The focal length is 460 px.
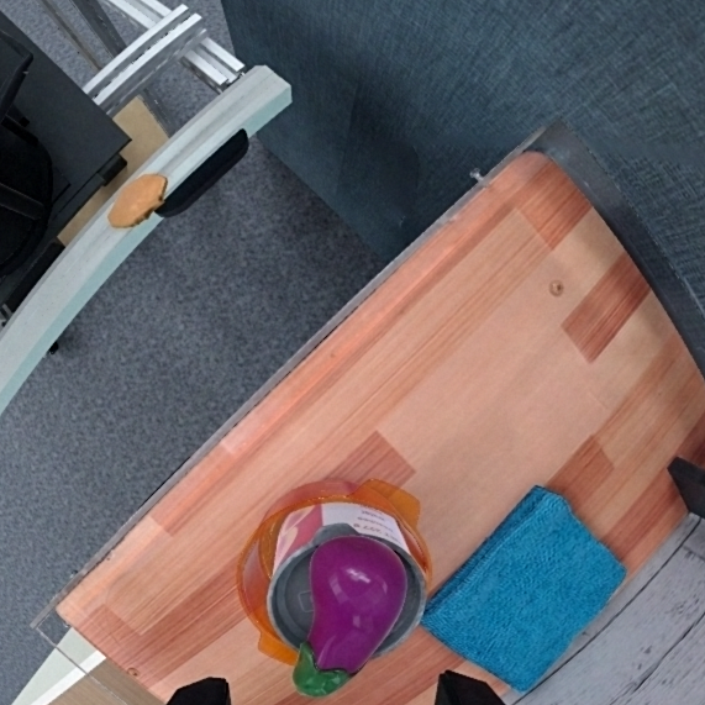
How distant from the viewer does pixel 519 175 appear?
0.750 feet

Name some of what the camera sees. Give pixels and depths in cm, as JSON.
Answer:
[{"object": "blue folded cloth", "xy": [482, 622], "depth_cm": 22.6}, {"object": "purple eggplant", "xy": [353, 614], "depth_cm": 14.4}]

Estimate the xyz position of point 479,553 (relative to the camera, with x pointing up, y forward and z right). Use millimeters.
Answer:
(-107, 229, 71)

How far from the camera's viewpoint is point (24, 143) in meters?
0.175

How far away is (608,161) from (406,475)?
0.681ft

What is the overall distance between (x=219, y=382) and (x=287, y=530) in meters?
0.641

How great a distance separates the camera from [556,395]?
0.234 m

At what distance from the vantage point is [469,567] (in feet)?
0.752

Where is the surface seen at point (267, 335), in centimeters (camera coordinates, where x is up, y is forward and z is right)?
(3.1, 81.1, -15.0)

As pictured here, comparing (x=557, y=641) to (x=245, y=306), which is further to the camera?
(x=245, y=306)

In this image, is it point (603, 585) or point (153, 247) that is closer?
point (603, 585)

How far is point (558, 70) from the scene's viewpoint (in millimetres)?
197

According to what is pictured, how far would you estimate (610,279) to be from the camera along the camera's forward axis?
23.6cm

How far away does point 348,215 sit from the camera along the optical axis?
760 mm

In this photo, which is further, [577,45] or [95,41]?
[95,41]

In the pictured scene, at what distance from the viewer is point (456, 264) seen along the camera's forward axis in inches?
8.93

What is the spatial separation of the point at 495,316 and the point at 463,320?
0.058 feet

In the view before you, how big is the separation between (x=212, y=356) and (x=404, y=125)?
55.9 centimetres
